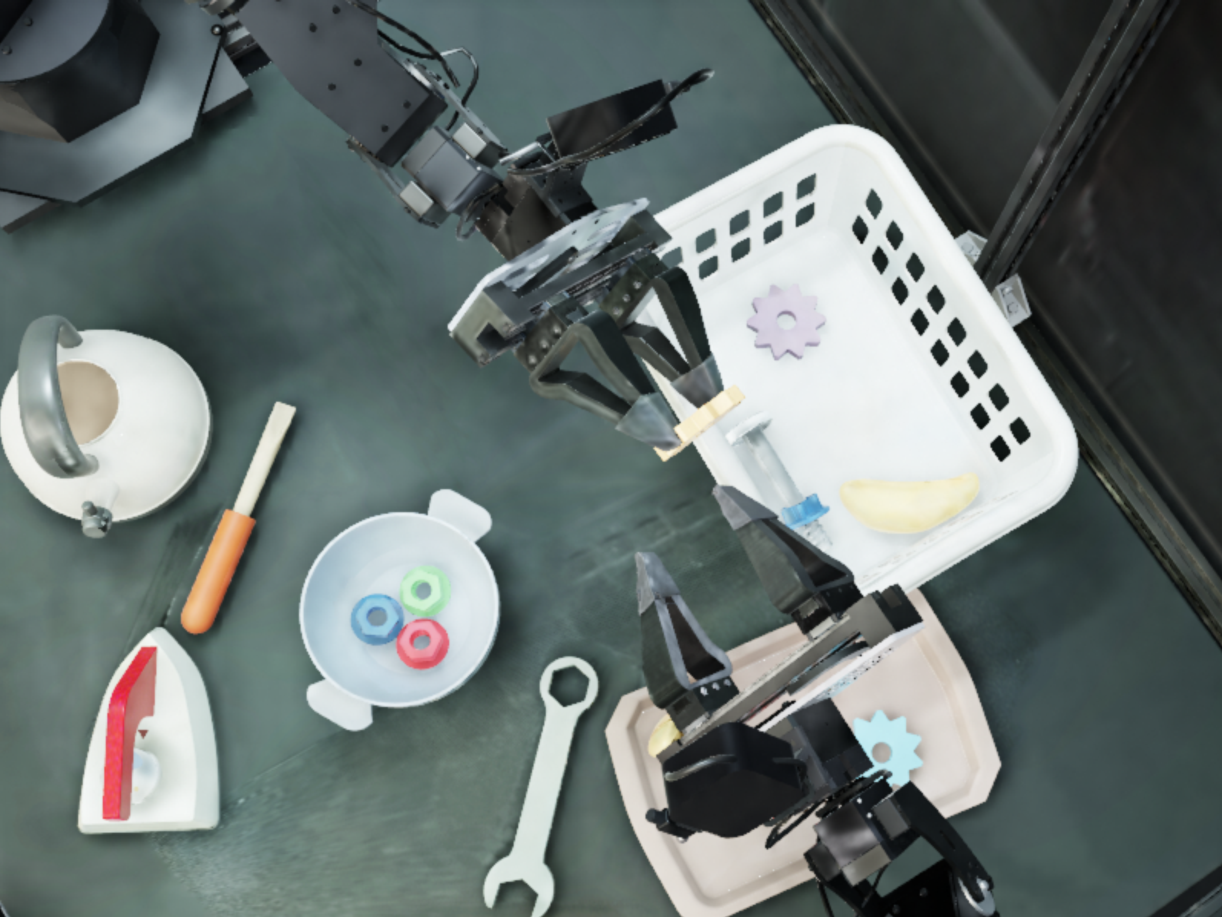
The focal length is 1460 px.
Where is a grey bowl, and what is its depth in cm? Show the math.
Pixel: (469, 623)
Edge pixels: (306, 647), (493, 573)
Span in the image = sqrt((493 - 306)**2 + (647 - 573)**2) = 201 px
Actual span ~ 12.0 cm
Distance = focal length * actual span / span in the image = 1460 * 12.0 / 201 = 87.2 cm
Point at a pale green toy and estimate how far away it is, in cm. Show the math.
Pixel: (528, 830)
Edge pixels: (522, 878), (582, 659)
Span in the image = sqrt((582 - 522)**2 + (878 - 659)**2) = 227 px
Actual span ~ 14.0 cm
Distance = focal length * actual span / span in the image = 1460 * 14.0 / 227 = 90.0 cm
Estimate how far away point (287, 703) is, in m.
0.926
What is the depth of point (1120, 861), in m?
0.941
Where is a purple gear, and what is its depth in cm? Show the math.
Pixel: (794, 298)
Edge pixels: (746, 322), (824, 322)
Span in the image = 824 - 746 = 78 px
Actual span ~ 5.3 cm
Distance = focal length * actual span / span in the image = 1460 * 5.3 / 78 = 99.2 cm
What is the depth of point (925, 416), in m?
0.989
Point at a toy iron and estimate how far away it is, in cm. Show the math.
Pixel: (151, 782)
Edge pixels: (148, 633), (148, 830)
Span in the image = 830 - 633 = 197 px
Actual span ~ 12.0 cm
Distance = focal length * actual span / span in the image = 1460 * 12.0 / 197 = 88.9 cm
